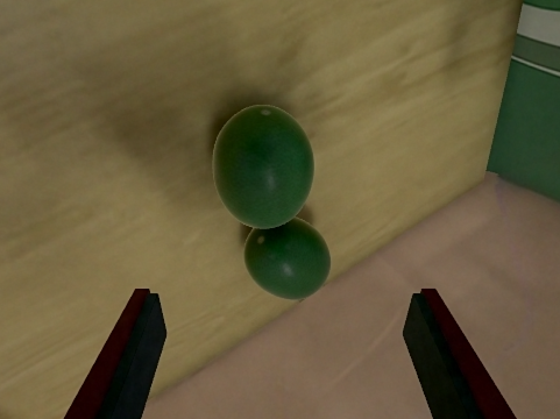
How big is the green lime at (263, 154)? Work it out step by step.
Physical size: about 6.6 cm
Edge pixels: (263, 104), (263, 229)
Size in pixels = 229 - 104 = 125 px
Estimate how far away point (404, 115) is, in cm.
27.3
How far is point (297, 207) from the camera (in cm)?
18.5
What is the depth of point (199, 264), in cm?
25.2
